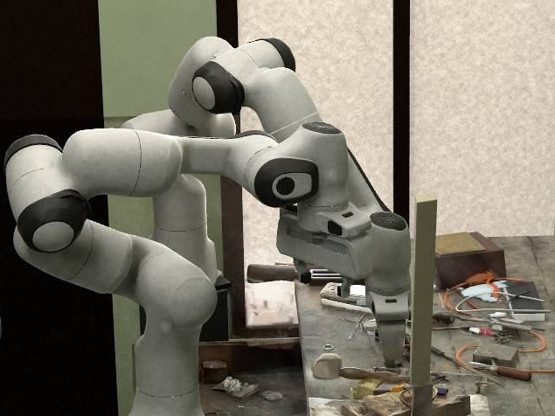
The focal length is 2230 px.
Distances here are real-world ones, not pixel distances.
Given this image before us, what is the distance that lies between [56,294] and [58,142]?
0.360 metres

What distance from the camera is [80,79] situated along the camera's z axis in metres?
4.819

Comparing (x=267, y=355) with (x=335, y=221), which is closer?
(x=335, y=221)

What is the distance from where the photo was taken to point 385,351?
165.02 inches

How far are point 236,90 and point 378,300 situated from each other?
48.2 centimetres

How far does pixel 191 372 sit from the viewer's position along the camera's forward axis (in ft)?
12.741

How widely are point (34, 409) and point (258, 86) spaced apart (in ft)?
3.978

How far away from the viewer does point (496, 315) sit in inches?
178.68

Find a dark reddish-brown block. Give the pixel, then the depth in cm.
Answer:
[467, 265], 465.6 cm

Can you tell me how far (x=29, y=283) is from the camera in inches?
196.16

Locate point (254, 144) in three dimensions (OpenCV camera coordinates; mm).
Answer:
(-38, -107, 3762)

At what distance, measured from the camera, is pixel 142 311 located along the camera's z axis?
476.0 centimetres

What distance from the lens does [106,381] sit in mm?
5070

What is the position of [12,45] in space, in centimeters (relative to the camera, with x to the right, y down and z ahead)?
(-56.8, -35.0, 478.9)

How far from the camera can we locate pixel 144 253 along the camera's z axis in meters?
3.836

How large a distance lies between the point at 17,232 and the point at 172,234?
967 mm

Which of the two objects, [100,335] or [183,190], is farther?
[100,335]

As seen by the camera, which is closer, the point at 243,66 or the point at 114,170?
the point at 114,170
